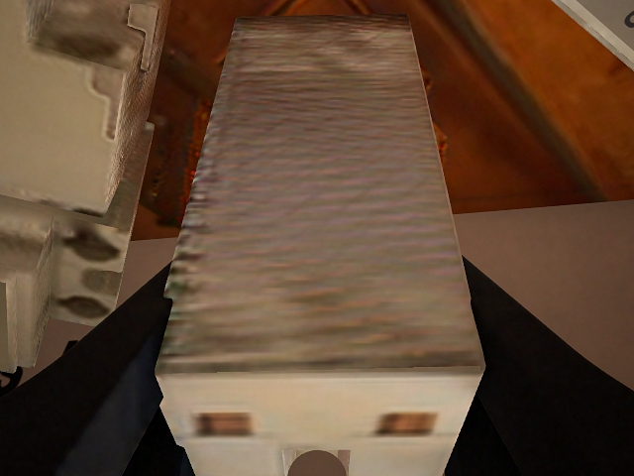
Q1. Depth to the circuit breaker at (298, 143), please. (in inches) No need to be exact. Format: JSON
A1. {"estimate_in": 4}

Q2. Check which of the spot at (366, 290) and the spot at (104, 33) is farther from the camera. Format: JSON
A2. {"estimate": "spot at (104, 33)"}

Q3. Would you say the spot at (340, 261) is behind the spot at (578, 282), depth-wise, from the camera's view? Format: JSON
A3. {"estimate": false}

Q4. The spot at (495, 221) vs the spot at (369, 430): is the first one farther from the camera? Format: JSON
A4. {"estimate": true}

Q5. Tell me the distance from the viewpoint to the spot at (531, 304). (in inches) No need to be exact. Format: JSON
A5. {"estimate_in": 5}

